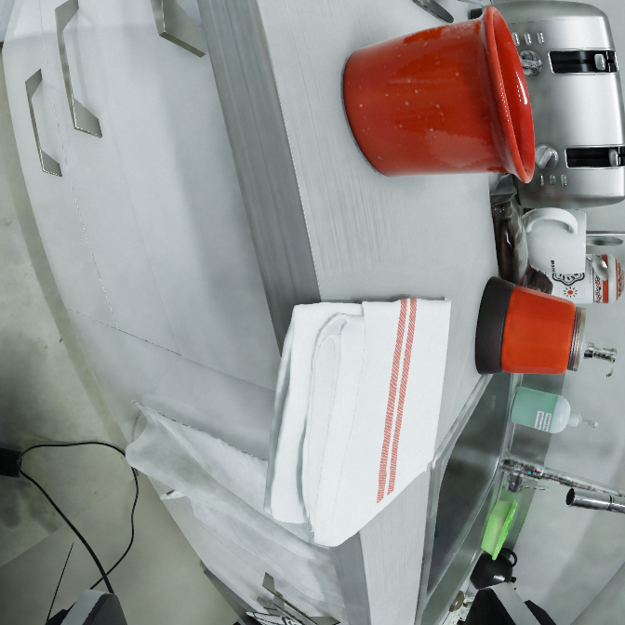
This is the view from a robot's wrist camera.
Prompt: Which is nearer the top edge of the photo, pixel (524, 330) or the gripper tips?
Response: pixel (524, 330)

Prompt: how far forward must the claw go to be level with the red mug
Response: 6.5 cm

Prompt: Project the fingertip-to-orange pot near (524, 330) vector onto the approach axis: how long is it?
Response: 26.4 cm

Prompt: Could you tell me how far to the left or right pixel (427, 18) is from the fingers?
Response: right 11.6 cm

